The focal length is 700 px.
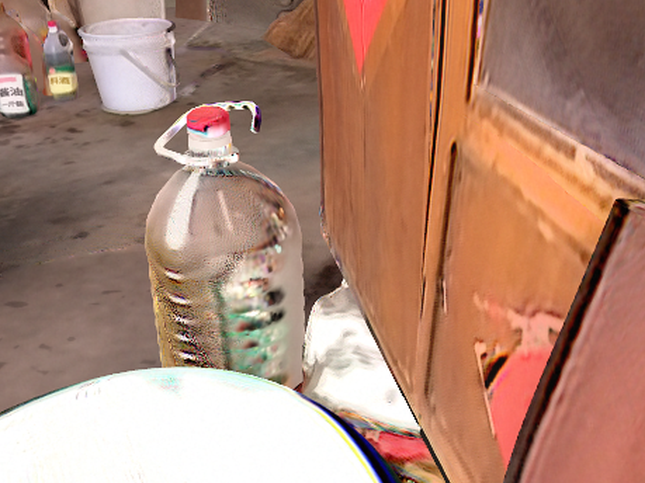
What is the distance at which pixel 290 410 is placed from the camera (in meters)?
0.56

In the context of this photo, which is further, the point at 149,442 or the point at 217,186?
the point at 217,186

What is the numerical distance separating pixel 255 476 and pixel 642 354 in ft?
1.43

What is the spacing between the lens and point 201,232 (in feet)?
2.24

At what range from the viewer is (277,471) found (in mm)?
576

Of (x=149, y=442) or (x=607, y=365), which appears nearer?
(x=607, y=365)

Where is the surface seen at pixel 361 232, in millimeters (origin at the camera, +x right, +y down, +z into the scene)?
(35, -8, 623)

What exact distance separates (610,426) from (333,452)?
33.1 cm

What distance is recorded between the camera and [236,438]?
59.1 centimetres

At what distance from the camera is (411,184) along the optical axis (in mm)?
468

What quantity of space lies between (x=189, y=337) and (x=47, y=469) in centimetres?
20.5

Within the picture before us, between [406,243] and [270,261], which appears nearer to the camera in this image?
[406,243]

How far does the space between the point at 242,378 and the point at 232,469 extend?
3.21 inches

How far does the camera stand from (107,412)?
59.1 cm

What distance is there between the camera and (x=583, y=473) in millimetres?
239

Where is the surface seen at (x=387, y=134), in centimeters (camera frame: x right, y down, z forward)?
(4.6, -7.7, 49.9)

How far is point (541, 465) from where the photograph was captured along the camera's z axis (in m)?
0.26
